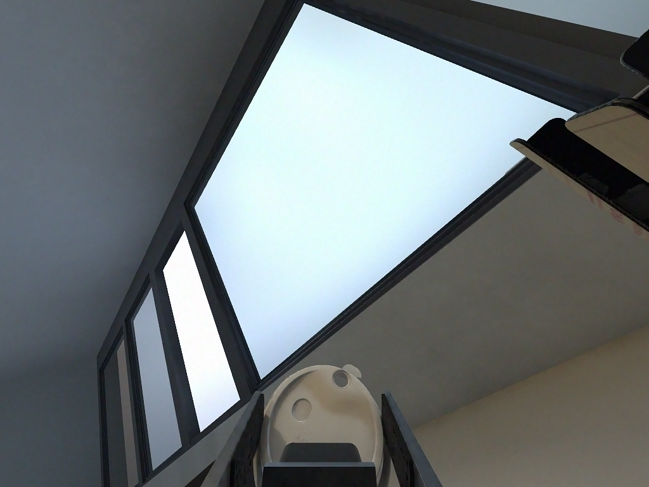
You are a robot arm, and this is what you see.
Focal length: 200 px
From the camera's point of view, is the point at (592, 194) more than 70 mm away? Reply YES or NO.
YES
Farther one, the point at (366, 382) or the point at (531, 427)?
The point at (366, 382)
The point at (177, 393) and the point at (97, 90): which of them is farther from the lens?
The point at (177, 393)
